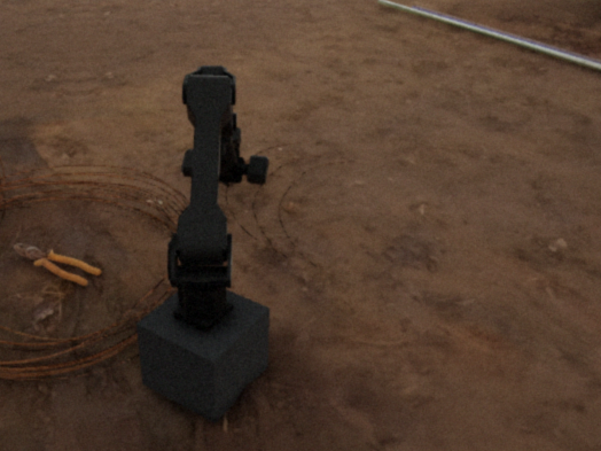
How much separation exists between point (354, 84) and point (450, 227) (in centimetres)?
81.3

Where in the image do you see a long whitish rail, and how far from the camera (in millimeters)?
[508,38], 2386 millimeters

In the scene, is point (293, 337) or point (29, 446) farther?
point (293, 337)

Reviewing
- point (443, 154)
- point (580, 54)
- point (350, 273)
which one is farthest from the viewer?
point (580, 54)

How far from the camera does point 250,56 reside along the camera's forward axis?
2.29 m

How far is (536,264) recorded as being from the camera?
1.35 m

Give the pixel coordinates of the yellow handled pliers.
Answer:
[24, 250]

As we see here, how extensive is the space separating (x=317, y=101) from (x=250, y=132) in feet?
0.90

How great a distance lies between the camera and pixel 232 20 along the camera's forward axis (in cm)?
263.1

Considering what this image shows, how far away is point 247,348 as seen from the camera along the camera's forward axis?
3.213 ft

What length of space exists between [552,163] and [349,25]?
116.3cm

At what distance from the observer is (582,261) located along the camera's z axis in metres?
1.35

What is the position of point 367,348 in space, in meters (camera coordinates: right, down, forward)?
(0.112, 0.206, 1.123)

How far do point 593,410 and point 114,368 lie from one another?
0.75 metres

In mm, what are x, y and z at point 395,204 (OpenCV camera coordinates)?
(214, -47, 1515)

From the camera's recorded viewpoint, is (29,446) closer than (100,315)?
Yes

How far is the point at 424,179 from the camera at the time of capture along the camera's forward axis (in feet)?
5.37

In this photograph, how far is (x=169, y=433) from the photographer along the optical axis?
0.96 metres

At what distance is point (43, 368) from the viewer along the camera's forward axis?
3.351 feet
